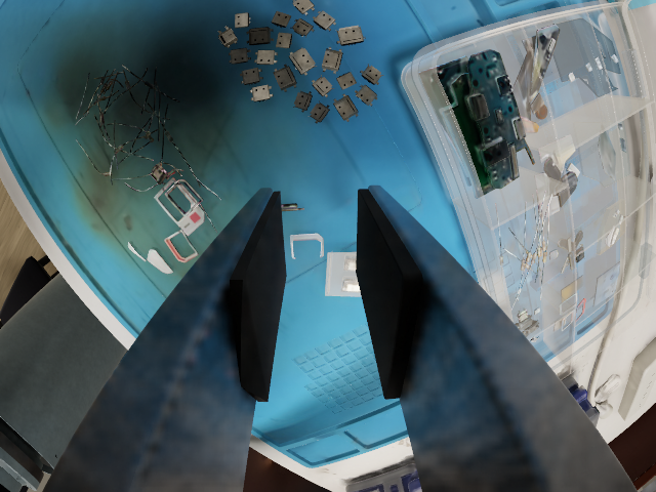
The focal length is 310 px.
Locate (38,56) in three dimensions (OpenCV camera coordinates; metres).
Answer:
(-0.155, -0.101, 0.089)

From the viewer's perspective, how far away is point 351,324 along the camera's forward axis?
16.1 centimetres

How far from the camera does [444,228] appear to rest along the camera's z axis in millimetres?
140

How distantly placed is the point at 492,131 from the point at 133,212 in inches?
6.27

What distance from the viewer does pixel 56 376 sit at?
222 mm

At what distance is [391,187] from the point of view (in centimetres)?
13.2

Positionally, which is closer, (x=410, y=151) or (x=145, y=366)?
(x=145, y=366)

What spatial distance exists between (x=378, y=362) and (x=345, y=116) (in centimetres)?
9.3

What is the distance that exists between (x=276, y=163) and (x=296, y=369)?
0.12 metres

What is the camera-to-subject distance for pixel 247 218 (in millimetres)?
63

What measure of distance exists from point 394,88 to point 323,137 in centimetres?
3.6

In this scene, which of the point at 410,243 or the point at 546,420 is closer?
the point at 546,420

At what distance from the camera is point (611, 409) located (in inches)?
9.41

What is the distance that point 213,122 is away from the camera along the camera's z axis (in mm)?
116

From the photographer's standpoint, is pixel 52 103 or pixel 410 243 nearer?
pixel 410 243

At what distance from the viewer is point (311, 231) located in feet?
0.46

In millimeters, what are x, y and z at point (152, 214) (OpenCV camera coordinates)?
(-85, -15, 131)
